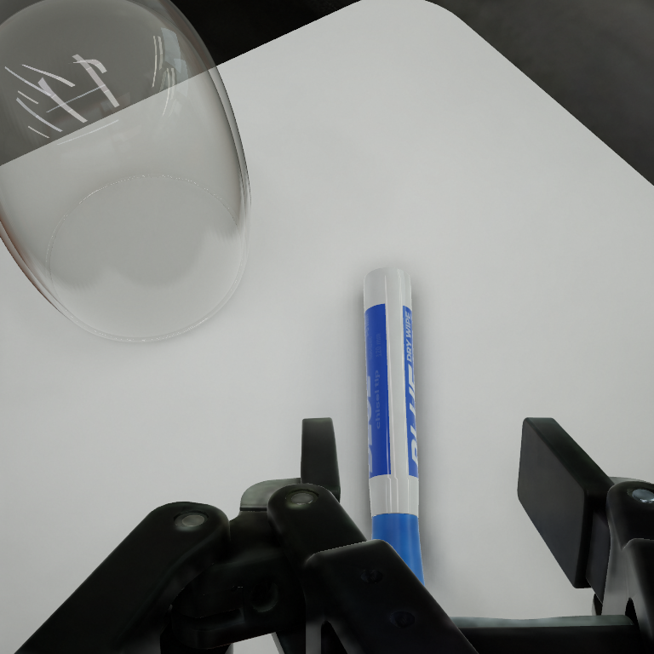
Going straight from the spot at pixel (336, 351) to the marker near (387, 329) covers 1.0 in.
The estimated depth of the marker near (387, 329) from the camera is 9.9 in.
The z-distance from the camera to the spot at pixel (377, 383) is 9.6 in.
The spot at pixel (336, 351) is at a depth of 10.5 in.
The picture puts the spot at pixel (329, 88) at a depth of 12.8 in.
